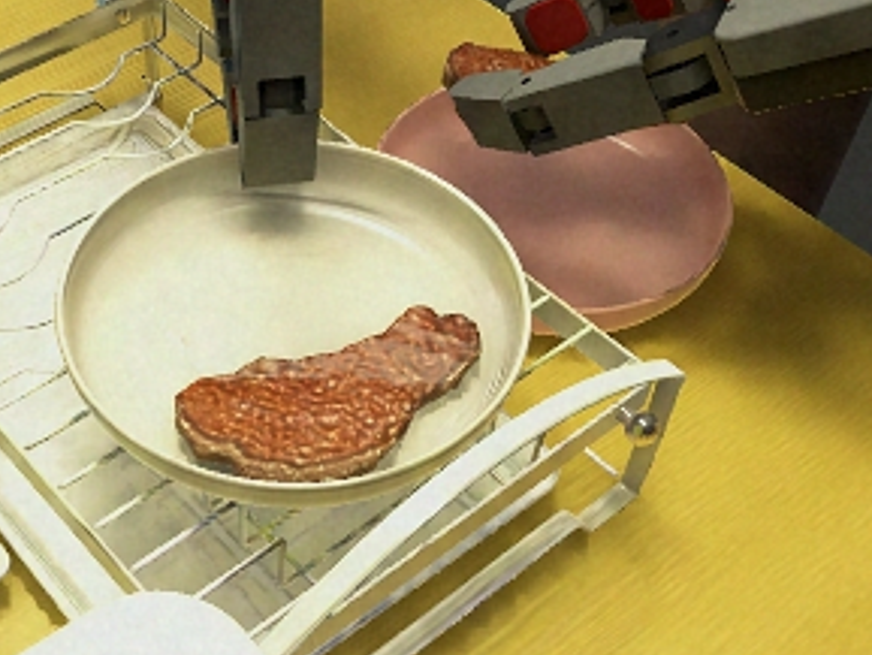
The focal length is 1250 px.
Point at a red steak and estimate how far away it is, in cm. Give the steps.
Pixel: (315, 418)
Endpoints: (193, 456), (479, 361)
Apparent size = √((479 - 193)² + (456 - 361)²) = 301 px
Physical size ≈ 13.6 cm
Depth = focal length × physical size / apparent size = 1250 × 13.6 / 301 = 56.5 cm
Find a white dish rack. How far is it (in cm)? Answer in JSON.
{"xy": [297, 623], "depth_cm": 46.2}
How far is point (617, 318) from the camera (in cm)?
67.5
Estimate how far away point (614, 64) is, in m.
0.592
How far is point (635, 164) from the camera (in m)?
0.786
